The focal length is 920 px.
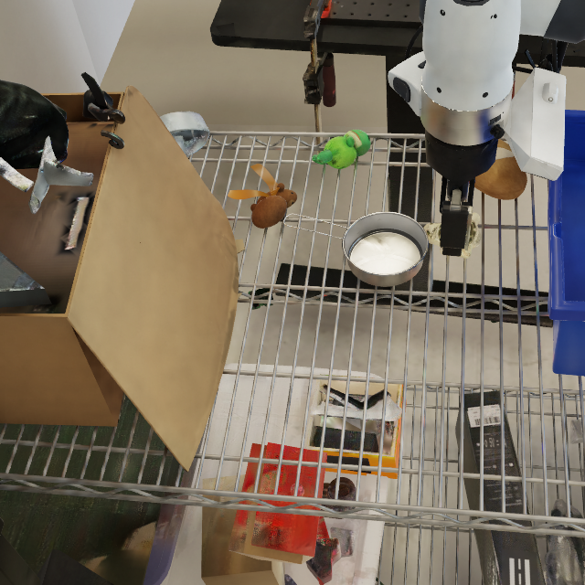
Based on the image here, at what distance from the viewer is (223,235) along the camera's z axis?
1.101 meters

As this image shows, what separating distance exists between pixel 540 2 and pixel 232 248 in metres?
0.445

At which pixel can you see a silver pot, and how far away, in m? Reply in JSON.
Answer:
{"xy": [380, 249], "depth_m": 1.086}

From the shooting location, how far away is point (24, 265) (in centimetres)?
89.1

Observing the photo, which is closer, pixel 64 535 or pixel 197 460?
pixel 64 535

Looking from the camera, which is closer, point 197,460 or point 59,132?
point 59,132

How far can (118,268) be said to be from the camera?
894 mm

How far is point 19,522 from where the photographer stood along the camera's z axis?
132.2cm

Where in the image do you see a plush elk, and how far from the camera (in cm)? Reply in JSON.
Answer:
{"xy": [268, 209], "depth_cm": 111.0}

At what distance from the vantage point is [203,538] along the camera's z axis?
3.986ft

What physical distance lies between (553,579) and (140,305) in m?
0.836

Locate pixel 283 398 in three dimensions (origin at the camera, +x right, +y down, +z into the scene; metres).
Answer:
(-0.014, 0.169, 1.466)

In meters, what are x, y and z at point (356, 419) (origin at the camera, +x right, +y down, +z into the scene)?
(0.093, 0.186, 1.353)

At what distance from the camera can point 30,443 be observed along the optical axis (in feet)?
3.183

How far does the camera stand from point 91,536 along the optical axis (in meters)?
1.298

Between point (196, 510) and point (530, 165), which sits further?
point (196, 510)

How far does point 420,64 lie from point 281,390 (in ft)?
2.231

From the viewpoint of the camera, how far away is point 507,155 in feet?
3.598

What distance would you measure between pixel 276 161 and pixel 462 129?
36.5 centimetres

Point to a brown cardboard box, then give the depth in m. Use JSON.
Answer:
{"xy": [140, 221], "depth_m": 0.957}
